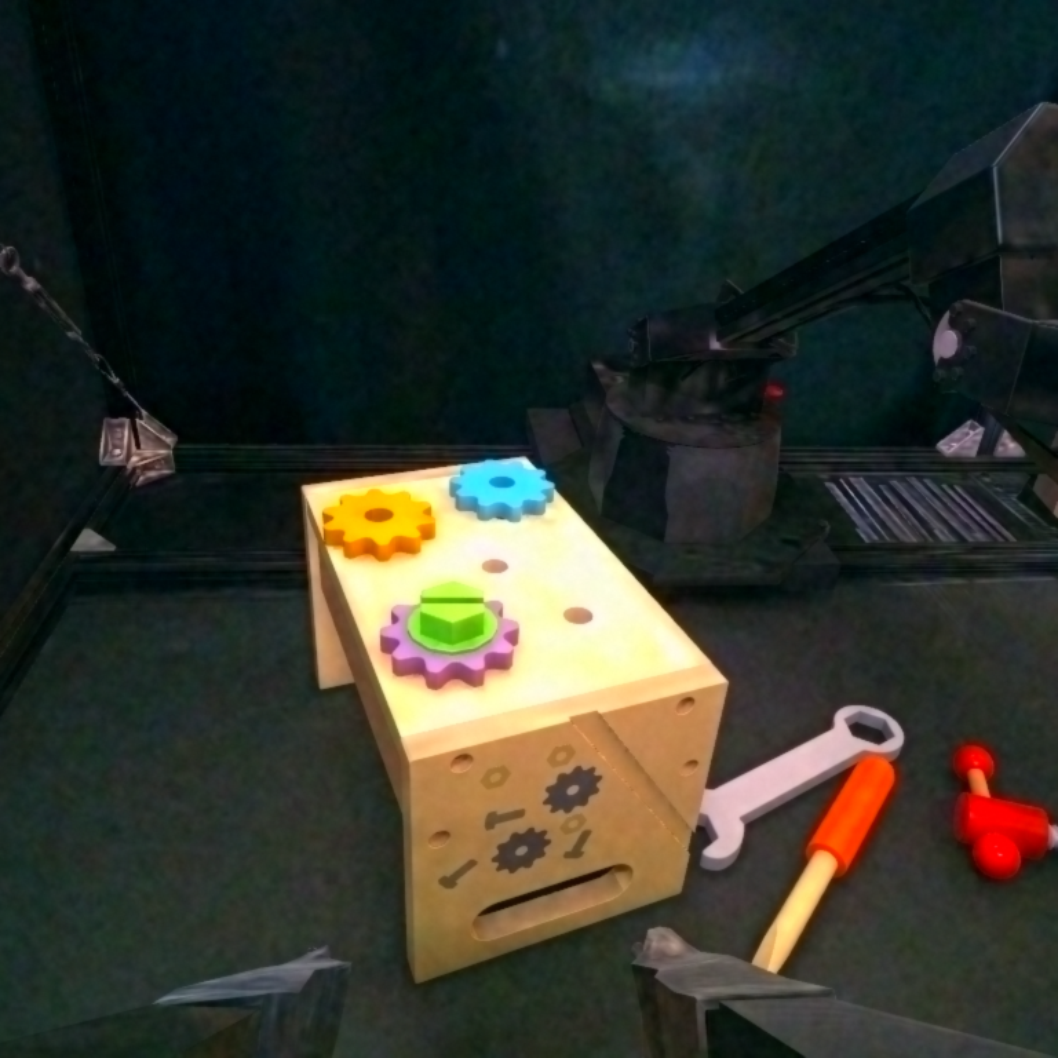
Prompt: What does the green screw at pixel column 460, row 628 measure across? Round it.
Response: In reality, the green screw at pixel column 460, row 628 is 3 centimeters wide.

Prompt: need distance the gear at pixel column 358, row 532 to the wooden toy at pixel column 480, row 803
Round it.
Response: Taking depth into account, the gear at pixel column 358, row 532 and the wooden toy at pixel column 480, row 803 are 14 centimeters apart.

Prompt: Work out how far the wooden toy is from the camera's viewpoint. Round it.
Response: From where the picture was taken, the wooden toy is about 31 centimeters away.

